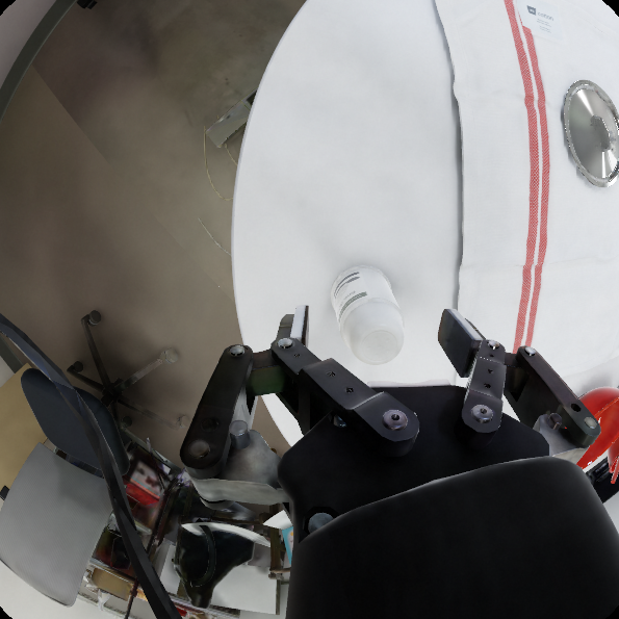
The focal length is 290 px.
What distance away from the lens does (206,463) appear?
6.3 cm

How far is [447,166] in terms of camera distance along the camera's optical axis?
0.17m

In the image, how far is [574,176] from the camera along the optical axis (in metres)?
0.16

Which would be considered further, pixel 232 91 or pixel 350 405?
pixel 232 91

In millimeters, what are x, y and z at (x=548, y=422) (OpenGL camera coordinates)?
(85, -40, -75)

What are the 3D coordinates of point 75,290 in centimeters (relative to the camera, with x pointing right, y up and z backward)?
(-105.3, 8.6, -103.3)

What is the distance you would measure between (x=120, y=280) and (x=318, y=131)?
113.5 cm

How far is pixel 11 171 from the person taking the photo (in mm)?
771

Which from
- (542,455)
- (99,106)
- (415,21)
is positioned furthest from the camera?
(99,106)

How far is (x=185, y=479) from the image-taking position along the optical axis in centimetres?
152.8

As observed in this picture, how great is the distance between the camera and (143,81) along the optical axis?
682 mm

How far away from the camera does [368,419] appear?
6.9 cm

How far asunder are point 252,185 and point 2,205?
1714mm

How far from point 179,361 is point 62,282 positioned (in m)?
0.69

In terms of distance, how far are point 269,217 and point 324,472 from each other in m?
0.17

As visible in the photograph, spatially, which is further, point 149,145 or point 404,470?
point 149,145

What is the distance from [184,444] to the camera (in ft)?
0.22
